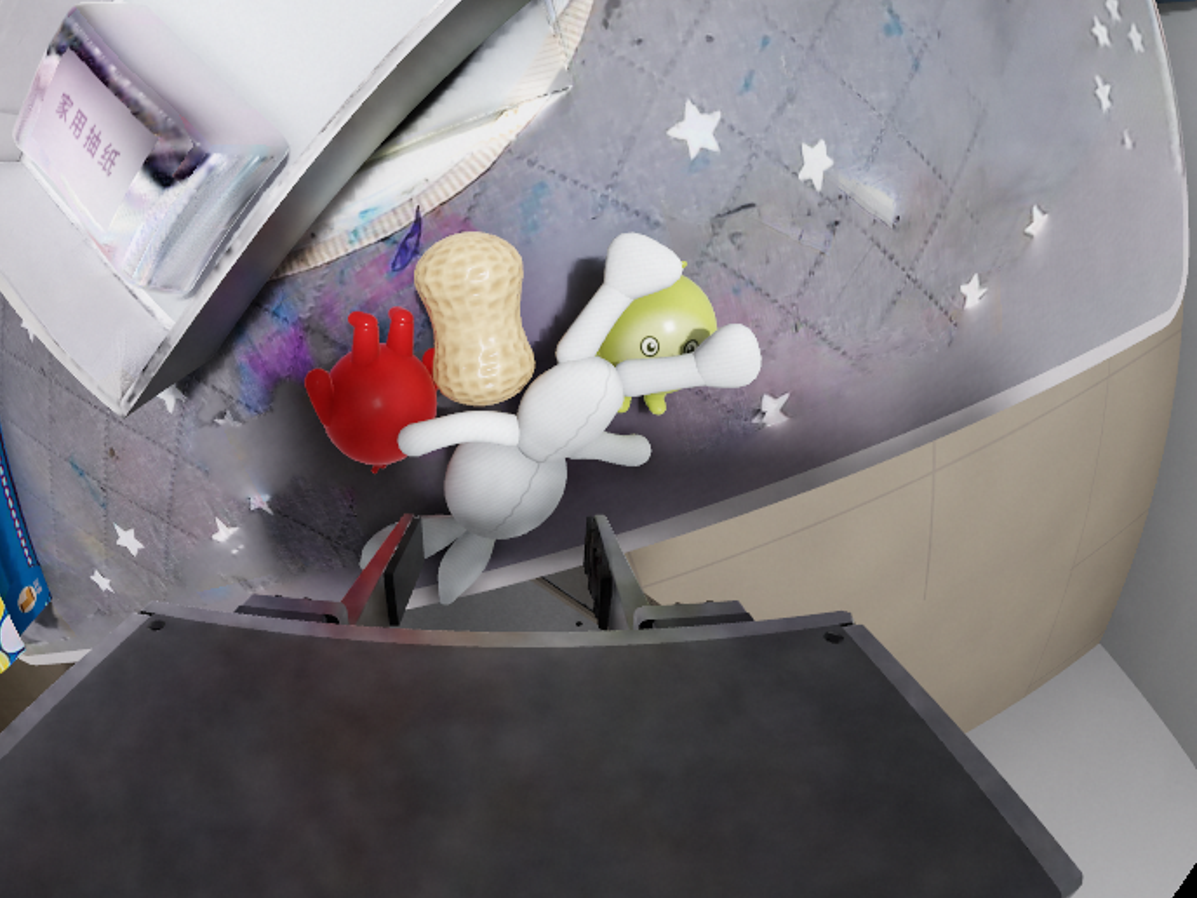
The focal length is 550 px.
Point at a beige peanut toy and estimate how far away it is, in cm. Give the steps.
Position in the image: (472, 324)
Edge pixels: (463, 233), (484, 405)
Size in the image = √((484 − 463)² + (405 − 233)²) = 173 px
Real size ≈ 6.7 cm
Depth = focal length × real size / size in the image = 550 × 6.7 / 173 = 21.3 cm
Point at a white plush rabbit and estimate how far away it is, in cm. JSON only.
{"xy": [515, 482], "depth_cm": 21.3}
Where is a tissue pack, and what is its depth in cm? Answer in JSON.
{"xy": [120, 101], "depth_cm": 13.7}
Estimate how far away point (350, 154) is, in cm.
17.8
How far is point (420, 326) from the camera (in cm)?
24.1
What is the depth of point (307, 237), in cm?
22.3
